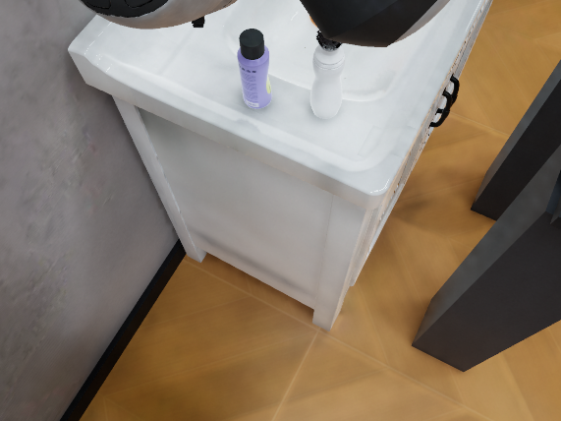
farther target (the white bottle at (323, 100), point (228, 177)): point (228, 177)
camera depth of point (437, 1): 0.270 m
point-to-point distance the shampoo bottle at (258, 85)–the white bottle at (323, 100): 0.090 m
the shampoo bottle at (258, 85) or point (517, 403) in front: the shampoo bottle at (258, 85)
